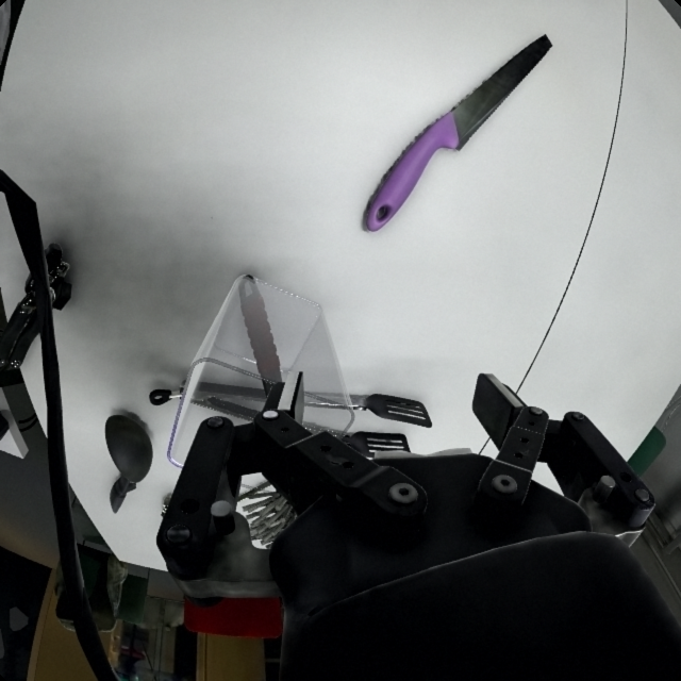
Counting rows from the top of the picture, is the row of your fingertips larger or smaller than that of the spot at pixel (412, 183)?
The row number is larger for the fingertips.
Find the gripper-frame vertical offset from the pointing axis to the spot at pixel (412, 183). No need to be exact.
Move 5 in up.
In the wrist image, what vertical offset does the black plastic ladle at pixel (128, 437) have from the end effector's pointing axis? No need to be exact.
Approximately 6 in down.
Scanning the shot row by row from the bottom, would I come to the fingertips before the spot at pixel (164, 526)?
No.
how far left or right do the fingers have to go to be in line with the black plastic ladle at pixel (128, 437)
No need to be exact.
From here, 11 in to the left.
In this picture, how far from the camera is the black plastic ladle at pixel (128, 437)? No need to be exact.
Depth: 13 in.
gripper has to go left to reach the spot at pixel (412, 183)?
No.
